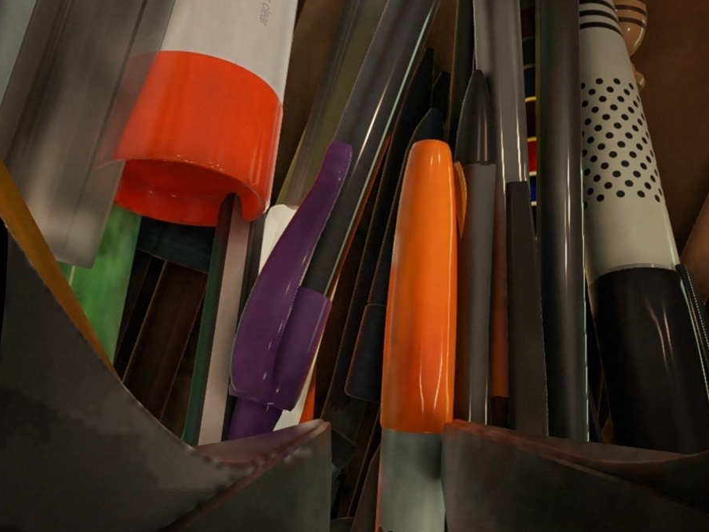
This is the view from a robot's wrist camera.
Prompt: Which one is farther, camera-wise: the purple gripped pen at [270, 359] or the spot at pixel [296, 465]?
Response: purple gripped pen at [270, 359]

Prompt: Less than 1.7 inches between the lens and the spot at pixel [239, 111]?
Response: Nope

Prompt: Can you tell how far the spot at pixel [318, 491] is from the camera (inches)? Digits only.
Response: 3.2

